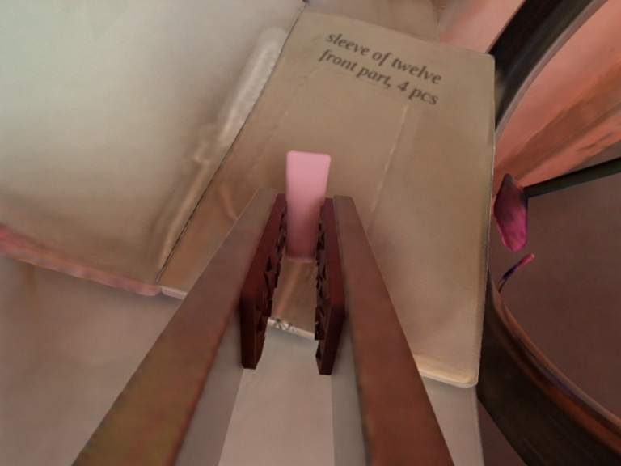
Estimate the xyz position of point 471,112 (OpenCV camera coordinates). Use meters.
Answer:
(0.098, -0.074, 0.161)

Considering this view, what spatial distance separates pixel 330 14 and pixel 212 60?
9.5 centimetres

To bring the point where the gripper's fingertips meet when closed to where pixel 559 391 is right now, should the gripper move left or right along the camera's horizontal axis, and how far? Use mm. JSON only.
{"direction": "right", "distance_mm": 112}

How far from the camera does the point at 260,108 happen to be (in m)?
0.155

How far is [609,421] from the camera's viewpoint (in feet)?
0.349

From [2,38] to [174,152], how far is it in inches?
2.77

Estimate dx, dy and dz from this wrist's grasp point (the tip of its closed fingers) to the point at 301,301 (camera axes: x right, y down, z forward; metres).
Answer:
(-0.002, 0.033, 0.040)

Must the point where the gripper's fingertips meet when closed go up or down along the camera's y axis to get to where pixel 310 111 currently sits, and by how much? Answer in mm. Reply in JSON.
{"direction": "up", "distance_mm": 68}

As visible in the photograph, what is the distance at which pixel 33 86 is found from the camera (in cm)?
10.7

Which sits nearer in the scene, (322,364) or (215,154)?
(322,364)

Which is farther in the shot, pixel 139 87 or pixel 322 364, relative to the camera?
pixel 139 87

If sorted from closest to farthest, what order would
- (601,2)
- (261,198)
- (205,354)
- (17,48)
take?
(205,354), (261,198), (17,48), (601,2)

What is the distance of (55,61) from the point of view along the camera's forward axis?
0.112 meters

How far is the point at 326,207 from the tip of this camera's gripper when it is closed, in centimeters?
1.2

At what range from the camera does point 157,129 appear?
0.128m

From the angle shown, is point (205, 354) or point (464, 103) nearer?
point (205, 354)

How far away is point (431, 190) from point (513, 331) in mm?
92

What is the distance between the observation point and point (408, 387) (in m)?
0.026

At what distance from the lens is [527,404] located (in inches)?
4.78

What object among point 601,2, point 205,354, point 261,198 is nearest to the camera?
point 205,354

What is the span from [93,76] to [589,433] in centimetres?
25.2

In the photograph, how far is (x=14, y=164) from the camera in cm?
10.1

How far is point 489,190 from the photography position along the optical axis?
144 millimetres

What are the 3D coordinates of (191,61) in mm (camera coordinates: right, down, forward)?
(-65, -94, 145)

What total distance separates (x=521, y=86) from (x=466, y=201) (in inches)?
4.49

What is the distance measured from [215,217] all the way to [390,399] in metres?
0.118

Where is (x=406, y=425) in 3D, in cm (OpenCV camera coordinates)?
(0.8, 1.7, 2.3)
